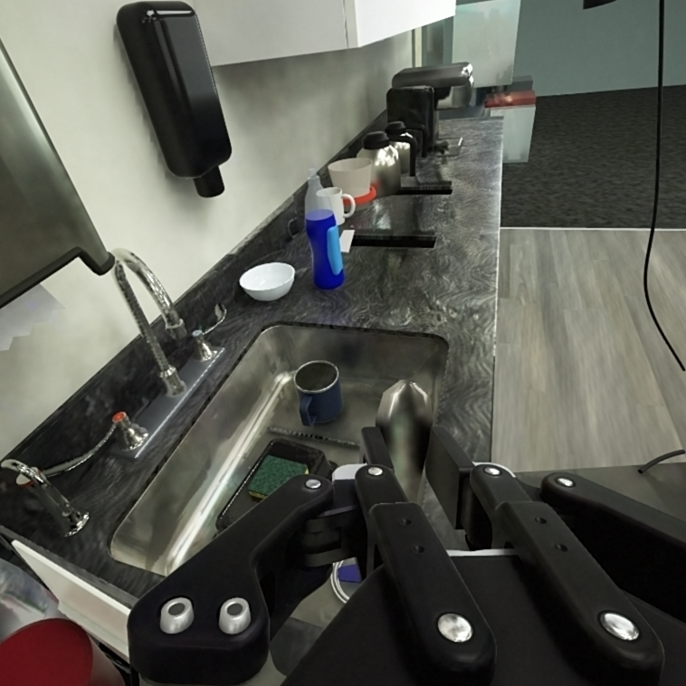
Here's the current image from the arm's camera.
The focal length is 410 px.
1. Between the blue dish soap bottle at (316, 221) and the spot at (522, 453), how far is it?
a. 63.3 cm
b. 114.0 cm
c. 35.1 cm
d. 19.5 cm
b. 114.0 cm
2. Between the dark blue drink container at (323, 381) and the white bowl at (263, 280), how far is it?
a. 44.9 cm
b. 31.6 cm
b. 31.6 cm
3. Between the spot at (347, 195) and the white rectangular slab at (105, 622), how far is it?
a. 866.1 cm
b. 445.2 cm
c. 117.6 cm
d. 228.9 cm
c. 117.6 cm
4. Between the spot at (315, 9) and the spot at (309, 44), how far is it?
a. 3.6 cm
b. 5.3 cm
b. 5.3 cm
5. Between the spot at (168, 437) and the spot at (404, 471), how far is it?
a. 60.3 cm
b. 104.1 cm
a. 60.3 cm
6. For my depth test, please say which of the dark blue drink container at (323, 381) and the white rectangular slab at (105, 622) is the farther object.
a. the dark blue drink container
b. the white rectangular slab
a. the dark blue drink container
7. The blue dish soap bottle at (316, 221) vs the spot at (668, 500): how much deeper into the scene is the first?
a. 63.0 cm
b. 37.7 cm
b. 37.7 cm
